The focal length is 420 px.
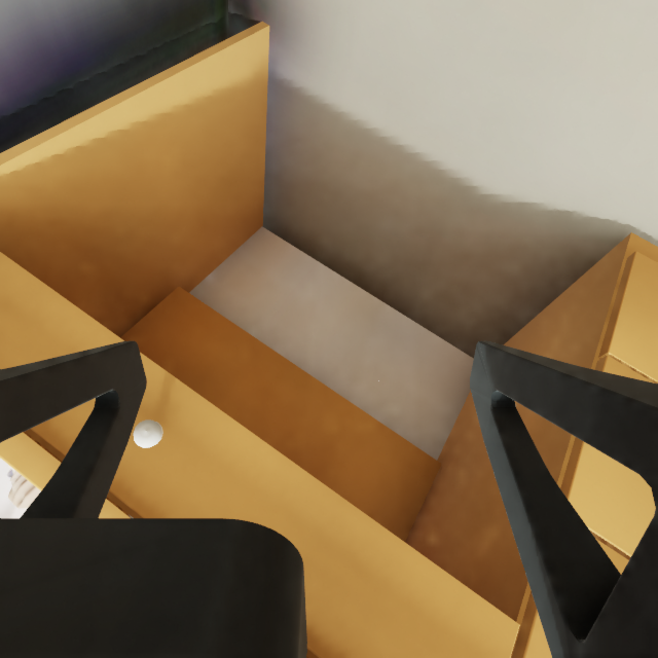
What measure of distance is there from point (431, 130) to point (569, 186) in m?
0.27

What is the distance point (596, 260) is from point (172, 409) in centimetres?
78.8

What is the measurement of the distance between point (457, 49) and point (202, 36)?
0.49 m

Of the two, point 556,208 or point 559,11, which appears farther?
point 556,208

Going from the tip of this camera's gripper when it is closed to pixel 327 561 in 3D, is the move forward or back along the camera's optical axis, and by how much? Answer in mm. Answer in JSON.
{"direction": "forward", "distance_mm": 262}

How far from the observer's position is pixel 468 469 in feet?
2.50

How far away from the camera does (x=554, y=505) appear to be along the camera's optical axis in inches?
3.37

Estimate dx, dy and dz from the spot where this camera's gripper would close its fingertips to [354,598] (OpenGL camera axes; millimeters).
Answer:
(28, -226, -251)

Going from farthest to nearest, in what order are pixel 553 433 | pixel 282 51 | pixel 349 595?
pixel 282 51
pixel 553 433
pixel 349 595

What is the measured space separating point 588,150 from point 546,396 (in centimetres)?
76.5

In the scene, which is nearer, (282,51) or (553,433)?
(553,433)

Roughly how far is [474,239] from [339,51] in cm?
45.4

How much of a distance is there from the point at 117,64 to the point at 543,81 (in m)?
0.69

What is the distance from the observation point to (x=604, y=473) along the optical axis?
1.528 ft

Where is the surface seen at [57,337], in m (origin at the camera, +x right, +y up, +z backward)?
(-0.283, -0.009, -0.435)

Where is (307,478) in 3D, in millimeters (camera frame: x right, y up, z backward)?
(-21, -146, -408)

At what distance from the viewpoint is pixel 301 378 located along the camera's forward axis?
0.99 m

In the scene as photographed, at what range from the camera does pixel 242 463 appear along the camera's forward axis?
405 millimetres

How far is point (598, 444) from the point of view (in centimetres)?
6.3

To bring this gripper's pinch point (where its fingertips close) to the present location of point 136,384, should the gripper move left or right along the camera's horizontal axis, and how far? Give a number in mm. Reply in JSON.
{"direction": "left", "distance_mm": 45}

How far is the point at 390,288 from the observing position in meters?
1.17

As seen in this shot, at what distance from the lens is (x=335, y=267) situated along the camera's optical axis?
4.045 ft

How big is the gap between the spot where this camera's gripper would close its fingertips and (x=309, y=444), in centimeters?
83.9

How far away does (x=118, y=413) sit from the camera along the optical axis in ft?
0.33

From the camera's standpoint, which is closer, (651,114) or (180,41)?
(651,114)

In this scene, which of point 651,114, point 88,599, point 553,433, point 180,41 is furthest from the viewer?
point 180,41

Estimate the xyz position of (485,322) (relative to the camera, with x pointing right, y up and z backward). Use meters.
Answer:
(0.396, 0.017, -1.056)
